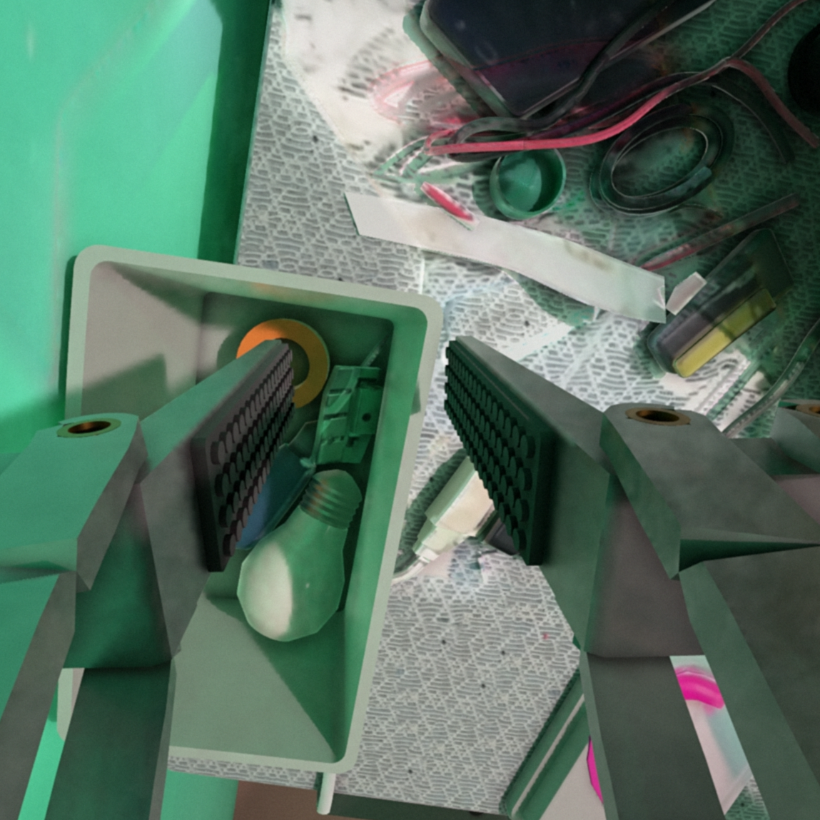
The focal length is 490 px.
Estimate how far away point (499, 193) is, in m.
0.212
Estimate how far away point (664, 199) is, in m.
0.214
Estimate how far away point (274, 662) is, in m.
0.219
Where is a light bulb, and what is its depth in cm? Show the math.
Location: (305, 551)
Edge pixels: (254, 628), (361, 497)
Size in pixels = sqrt((361 - 254)**2 + (628 - 497)**2) = 169 px
Actual size ~ 7.3 cm
Distance from the camera = focal length * actual size / size in pixels = 490 * 7.3 / 169 = 21.2 cm
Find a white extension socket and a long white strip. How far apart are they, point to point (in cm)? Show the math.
White extension socket: pixel (463, 511), depth ~ 23.2 cm
Long white strip: pixel (492, 236), depth ~ 22.4 cm
Offset in the image plane ~ 12.7 cm
Depth offset = 23.2 - 22.4 = 0.8 cm
Distance = sqrt(offset in the image plane**2 + depth offset**2) = sqrt(12.7**2 + 0.8**2) = 12.7 cm
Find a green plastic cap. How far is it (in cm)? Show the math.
Location: (526, 193)
Edge pixels: (490, 193), (565, 175)
Size in pixels = sqrt((565 - 490)**2 + (193 - 175)**2) = 77 px
Actual size ~ 3.2 cm
Distance from the camera = focal length * actual size / size in pixels = 490 * 3.2 / 77 = 20.4 cm
